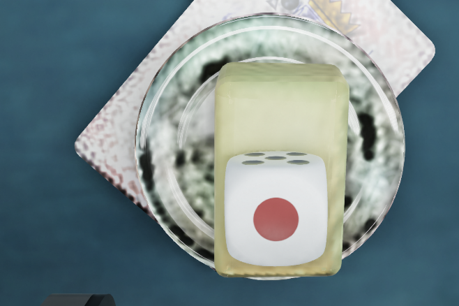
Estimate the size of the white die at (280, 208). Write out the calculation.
Actual size ≈ 1.7 cm
Opposite edges: (224, 208), (327, 208)
Size in pixels = 327 - 224 = 103 px
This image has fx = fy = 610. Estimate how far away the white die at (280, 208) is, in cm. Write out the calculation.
Distance from the camera = focal length * actual size / size in pixels = 610 * 1.7 / 103 = 10.1 cm
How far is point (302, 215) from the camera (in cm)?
10.1
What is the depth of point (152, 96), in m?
0.131
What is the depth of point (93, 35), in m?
0.164
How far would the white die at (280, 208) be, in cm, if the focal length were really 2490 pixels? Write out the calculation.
Distance from the camera = focal length * actual size / size in pixels = 2490 * 1.7 / 103 = 41.1 cm
